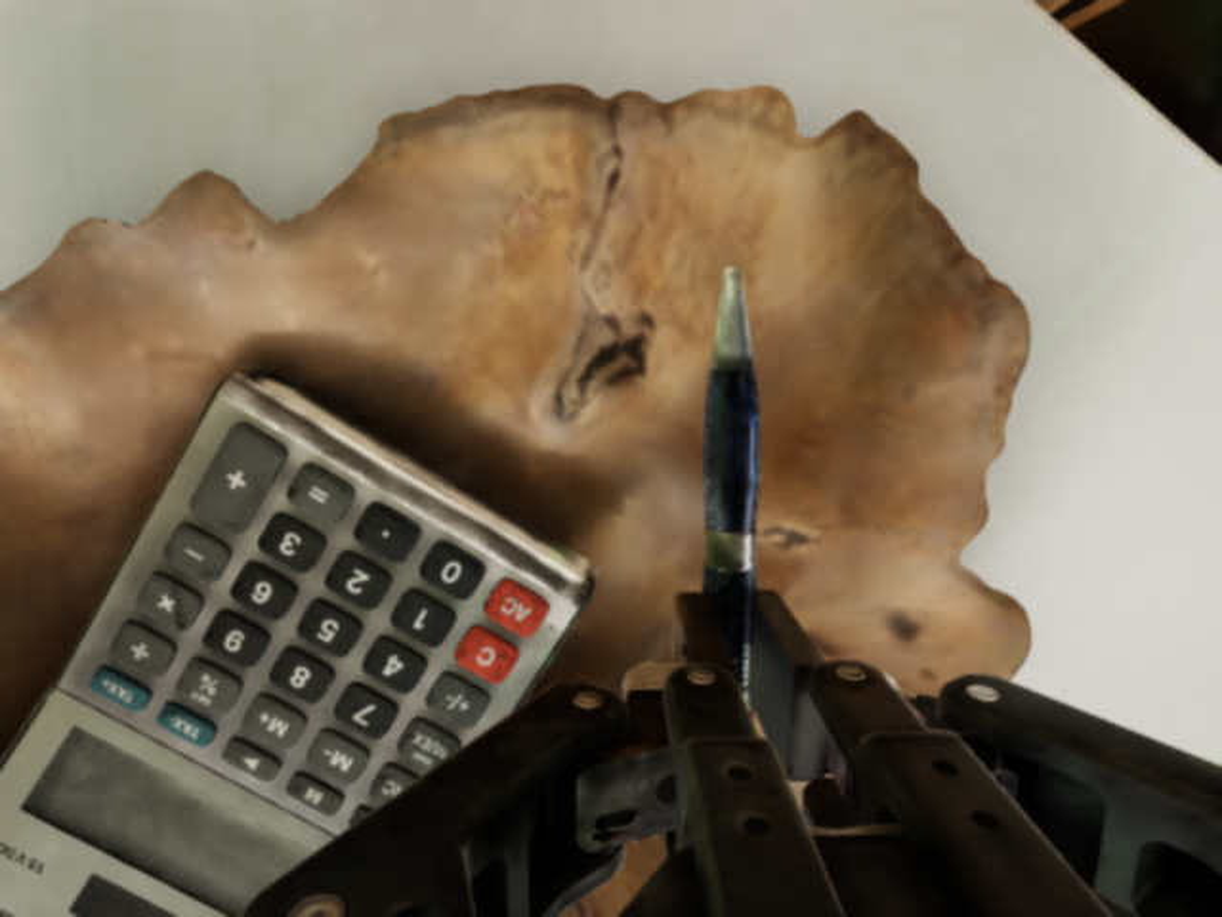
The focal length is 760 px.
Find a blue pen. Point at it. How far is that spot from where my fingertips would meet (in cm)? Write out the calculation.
Where the fingertips would meet: at (723, 632), depth ≈ 16.6 cm
Blue pen: at (730, 583), depth ≈ 15.3 cm
Ahead = object depth - fingertip depth = 15.3 - 16.6 = -1.3 cm
Right of the fingertips ≈ -0.1 cm
Down from the fingertips ≈ -1.3 cm
Straight-line distance = √(ahead² + right² + down²) = √((-1.3)² + (-0.1)² + (-1.3)²) = 1.8 cm
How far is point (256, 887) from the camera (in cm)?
19.2
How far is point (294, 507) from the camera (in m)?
0.18
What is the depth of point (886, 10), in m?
0.20
